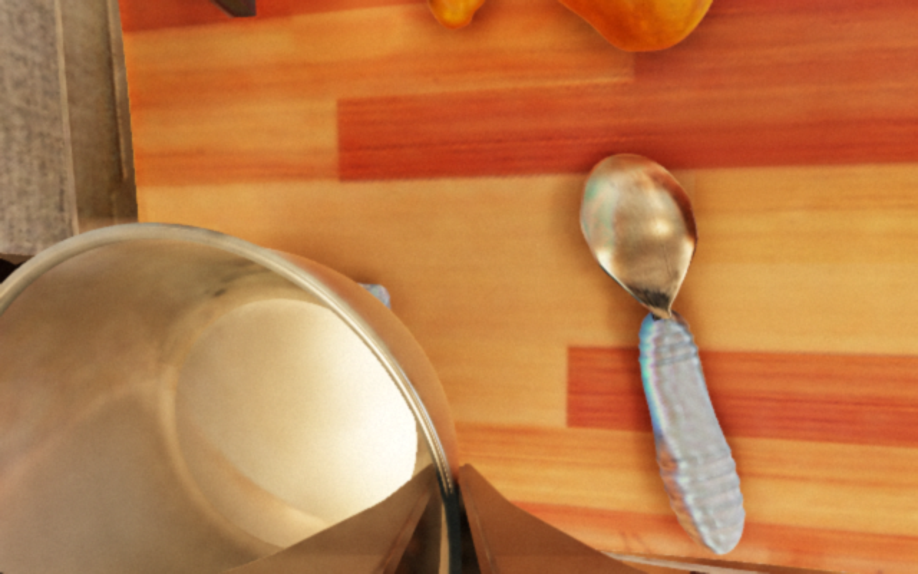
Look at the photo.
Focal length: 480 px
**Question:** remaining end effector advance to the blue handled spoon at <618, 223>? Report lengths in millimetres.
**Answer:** 66 millimetres.

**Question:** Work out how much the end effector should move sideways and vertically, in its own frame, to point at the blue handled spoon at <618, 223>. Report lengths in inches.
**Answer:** 2.0 inches to the right; 1.3 inches up.

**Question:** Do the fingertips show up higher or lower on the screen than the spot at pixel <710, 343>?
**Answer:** Lower.

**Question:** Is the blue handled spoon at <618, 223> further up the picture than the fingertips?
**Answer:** Yes.

